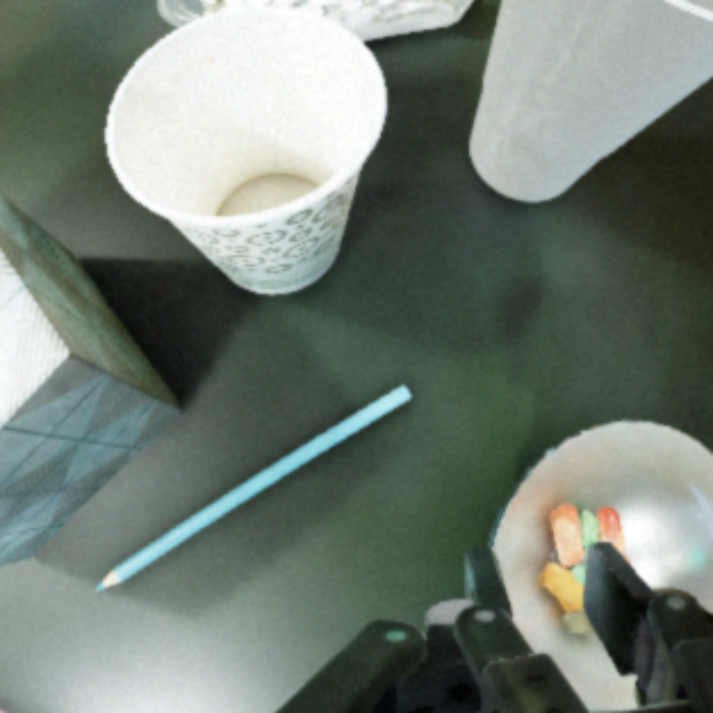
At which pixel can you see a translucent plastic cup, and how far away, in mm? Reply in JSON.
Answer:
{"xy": [595, 67], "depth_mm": 170}

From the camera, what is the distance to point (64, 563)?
0.257m

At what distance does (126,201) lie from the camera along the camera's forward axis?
295 millimetres

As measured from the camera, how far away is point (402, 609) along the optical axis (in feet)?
0.837

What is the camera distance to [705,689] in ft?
0.235

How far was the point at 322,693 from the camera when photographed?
87mm

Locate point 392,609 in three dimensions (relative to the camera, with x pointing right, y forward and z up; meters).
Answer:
(0.016, 0.255, -0.115)

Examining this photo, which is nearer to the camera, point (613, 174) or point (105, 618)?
point (105, 618)

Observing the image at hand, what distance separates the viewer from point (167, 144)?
219mm

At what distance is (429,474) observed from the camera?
10.57 inches

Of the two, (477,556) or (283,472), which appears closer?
(477,556)

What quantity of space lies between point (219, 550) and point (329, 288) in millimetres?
132

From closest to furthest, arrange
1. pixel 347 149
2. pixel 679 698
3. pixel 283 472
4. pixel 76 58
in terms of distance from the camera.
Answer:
pixel 679 698 → pixel 347 149 → pixel 283 472 → pixel 76 58

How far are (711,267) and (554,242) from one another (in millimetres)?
96

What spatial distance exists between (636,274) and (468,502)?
5.94 inches

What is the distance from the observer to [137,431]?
0.243 m

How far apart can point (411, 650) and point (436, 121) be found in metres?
0.278

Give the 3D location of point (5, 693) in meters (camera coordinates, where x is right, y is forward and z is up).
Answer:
(-0.190, 0.241, -0.161)

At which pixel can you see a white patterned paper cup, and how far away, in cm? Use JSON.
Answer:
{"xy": [283, 146], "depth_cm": 26.7}
